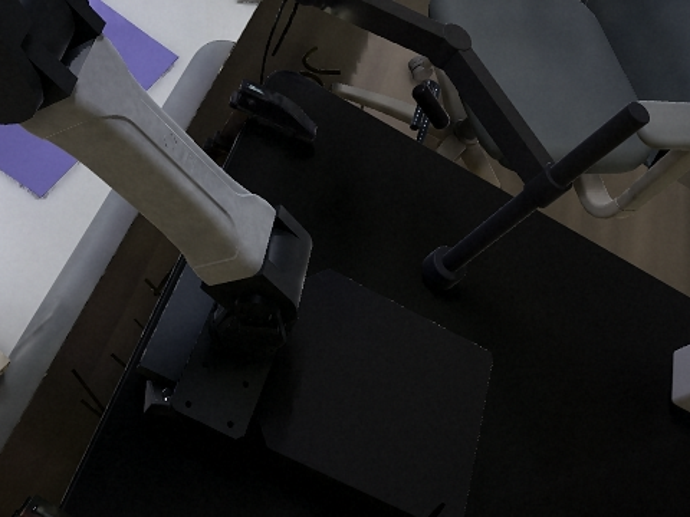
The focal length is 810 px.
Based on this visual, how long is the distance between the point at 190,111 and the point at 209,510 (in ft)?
1.483

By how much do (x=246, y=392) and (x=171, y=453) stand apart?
8.5cm

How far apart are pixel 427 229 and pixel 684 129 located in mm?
677

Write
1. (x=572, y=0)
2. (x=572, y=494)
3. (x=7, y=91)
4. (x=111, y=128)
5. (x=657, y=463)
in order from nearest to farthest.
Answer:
(x=7, y=91)
(x=111, y=128)
(x=572, y=494)
(x=657, y=463)
(x=572, y=0)

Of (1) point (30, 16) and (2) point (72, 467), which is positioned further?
(2) point (72, 467)

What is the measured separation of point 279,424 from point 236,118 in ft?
1.196

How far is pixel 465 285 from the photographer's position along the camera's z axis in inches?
37.28

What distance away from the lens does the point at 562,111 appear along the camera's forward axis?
1.704 meters

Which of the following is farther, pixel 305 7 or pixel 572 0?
pixel 305 7

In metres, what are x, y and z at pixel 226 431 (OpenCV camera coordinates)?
(-0.101, 0.147, 0.683)

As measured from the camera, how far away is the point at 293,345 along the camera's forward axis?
2.492 ft

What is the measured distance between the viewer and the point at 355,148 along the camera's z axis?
966 mm

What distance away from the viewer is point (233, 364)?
2.344 ft

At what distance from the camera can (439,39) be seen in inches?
30.97

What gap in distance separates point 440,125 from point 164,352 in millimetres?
532

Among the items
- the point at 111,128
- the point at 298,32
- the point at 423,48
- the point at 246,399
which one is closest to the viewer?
the point at 111,128

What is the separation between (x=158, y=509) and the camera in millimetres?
680

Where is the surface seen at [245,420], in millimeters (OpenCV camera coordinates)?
(-86, 140, 696)

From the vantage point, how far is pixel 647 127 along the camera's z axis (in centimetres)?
135.8

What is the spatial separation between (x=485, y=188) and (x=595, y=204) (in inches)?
31.88

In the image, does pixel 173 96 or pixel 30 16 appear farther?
pixel 173 96

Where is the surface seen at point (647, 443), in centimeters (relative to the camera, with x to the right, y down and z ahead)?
(35.2, 21.5, 96.5)

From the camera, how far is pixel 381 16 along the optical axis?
30.27 inches
